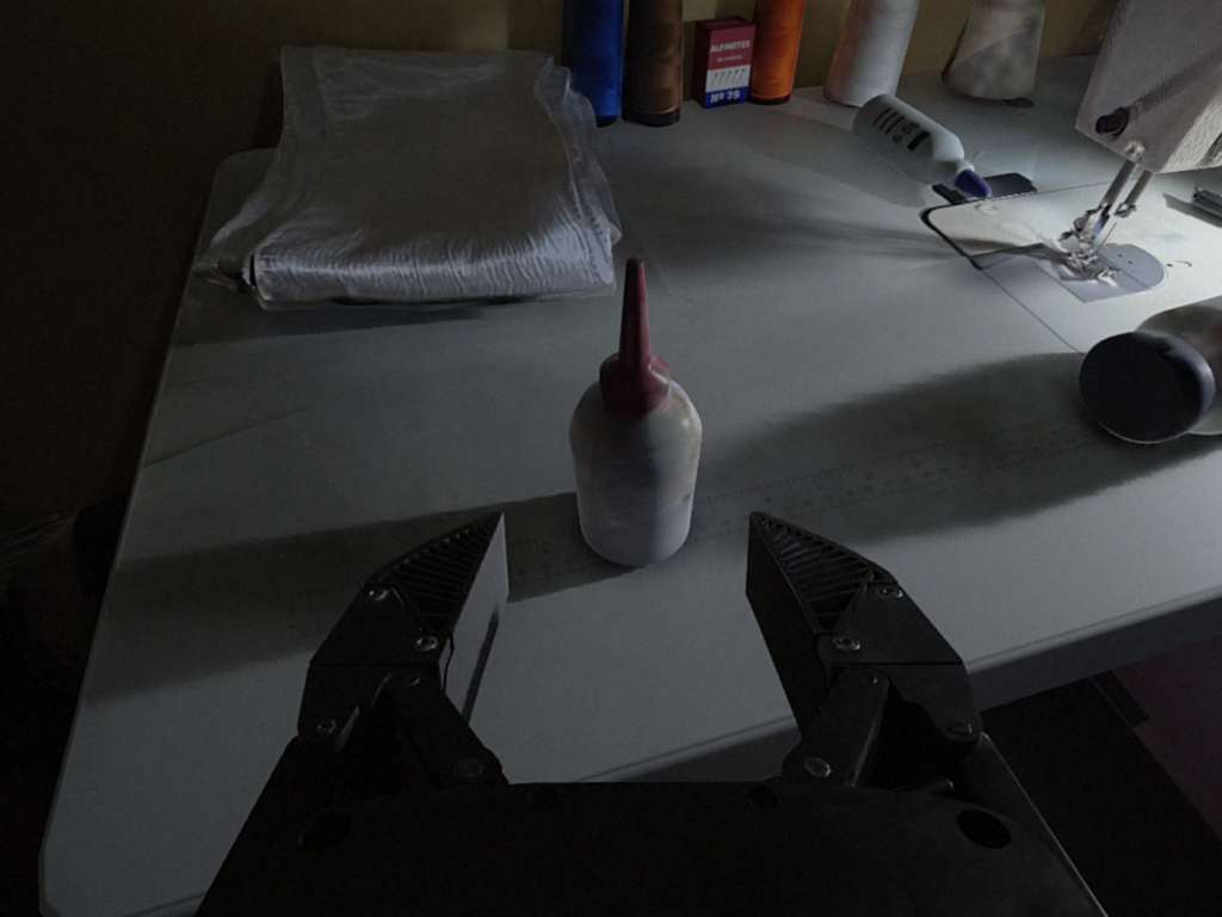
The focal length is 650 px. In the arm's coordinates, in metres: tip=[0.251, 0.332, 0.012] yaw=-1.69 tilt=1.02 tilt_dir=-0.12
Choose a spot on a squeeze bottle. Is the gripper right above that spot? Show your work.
Squeeze bottle: at (628, 503)
Where the gripper would land: (622, 636)
Gap right in the picture ≈ 0.002 m
Gap up in the picture ≈ 0.028 m
Picture right, in the arm's axes = (cos(yaw), sin(yaw)) = (cos(-1.69), sin(-1.69)) = (-0.119, -0.993)
Picture up, in the arm's axes = (-sin(yaw), cos(yaw)) = (0.993, -0.119)
Move = gap right × picture right + gap up × picture up = 0.002 × (-0.119, -0.993) + 0.028 × (0.993, -0.119) = (0.028, -0.005) m
Goal = tip + move = (0.251, 0.332) + (0.028, -0.005) = (0.279, 0.327) m
Length of the move = √(0.028² + (-0.005)²) = 0.028 m
Lined up (within 0.02 m)? 0.028 ≥ 0.02, so no
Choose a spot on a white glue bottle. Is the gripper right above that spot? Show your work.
White glue bottle: at (902, 142)
Where the gripper would land: (622, 636)
Gap right in the picture ≈ 0.210 m
Gap up in the picture ≈ 0.378 m
Picture right, in the arm's axes = (cos(yaw), sin(yaw)) = (cos(-1.69), sin(-1.69)) = (-0.119, -0.993)
Picture up, in the arm's axes = (-sin(yaw), cos(yaw)) = (0.993, -0.119)
Move = gap right × picture right + gap up × picture up = 0.210 × (-0.119, -0.993) + 0.378 × (0.993, -0.119) = (0.350, -0.254) m
Goal = tip + move = (0.251, 0.332) + (0.350, -0.254) = (0.601, 0.078) m
Length of the move = √(0.350² + (-0.254)²) = 0.432 m
Lined up (within 0.02 m)? 0.432 ≥ 0.02, so no
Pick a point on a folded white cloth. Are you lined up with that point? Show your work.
Folded white cloth: at (365, 149)
Where the gripper would land: (622, 636)
Gap right in the picture ≈ -0.167 m
Gap up in the picture ≈ 0.322 m
Picture right, in the arm's axes = (cos(yaw), sin(yaw)) = (cos(-1.69), sin(-1.69)) = (-0.119, -0.993)
Picture up, in the arm's axes = (-sin(yaw), cos(yaw)) = (0.993, -0.119)
Move = gap right × picture right + gap up × picture up = -0.167 × (-0.119, -0.993) + 0.322 × (0.993, -0.119) = (0.340, 0.128) m
Goal = tip + move = (0.251, 0.332) + (0.340, 0.128) = (0.591, 0.460) m
Length of the move = √(0.340² + 0.128²) = 0.363 m
Lined up (within 0.02 m)? 0.363 ≥ 0.02, so no
